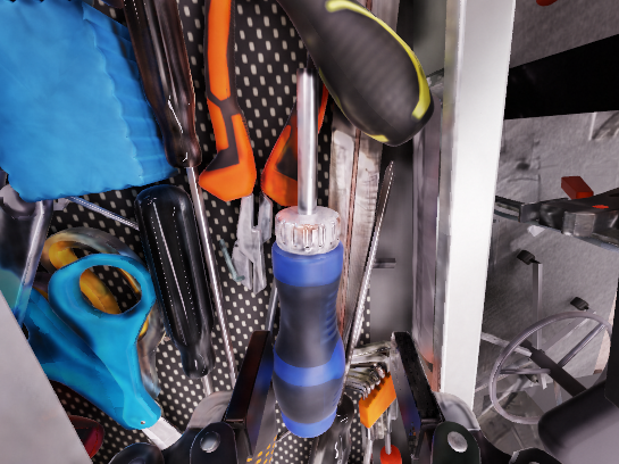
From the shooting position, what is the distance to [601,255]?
1.089m

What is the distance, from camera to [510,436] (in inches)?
54.59

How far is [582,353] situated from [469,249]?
1831 millimetres

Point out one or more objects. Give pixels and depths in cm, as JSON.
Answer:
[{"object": "dark fluted screwdriver", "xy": [167, 59], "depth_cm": 10.4}, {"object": "orange handled pliers", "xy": [236, 164], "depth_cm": 12.1}]

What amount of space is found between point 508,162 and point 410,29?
1.057 metres

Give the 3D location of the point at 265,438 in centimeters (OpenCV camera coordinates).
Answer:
(-2.5, 12.1, 16.6)

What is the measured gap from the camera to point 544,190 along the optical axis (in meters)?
0.971

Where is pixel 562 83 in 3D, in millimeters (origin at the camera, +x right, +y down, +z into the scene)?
(296, -173, 290)

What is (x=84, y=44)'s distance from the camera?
90 millimetres

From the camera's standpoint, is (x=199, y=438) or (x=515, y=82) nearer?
(x=199, y=438)

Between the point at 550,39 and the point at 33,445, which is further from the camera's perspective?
the point at 550,39

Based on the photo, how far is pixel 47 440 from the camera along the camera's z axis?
0.308ft

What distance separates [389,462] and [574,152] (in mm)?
1263

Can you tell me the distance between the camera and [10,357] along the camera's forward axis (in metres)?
0.086

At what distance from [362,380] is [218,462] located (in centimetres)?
11.0

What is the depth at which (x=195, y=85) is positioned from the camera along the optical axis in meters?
0.123

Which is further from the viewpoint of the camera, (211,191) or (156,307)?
(156,307)

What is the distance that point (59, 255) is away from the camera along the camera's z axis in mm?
136
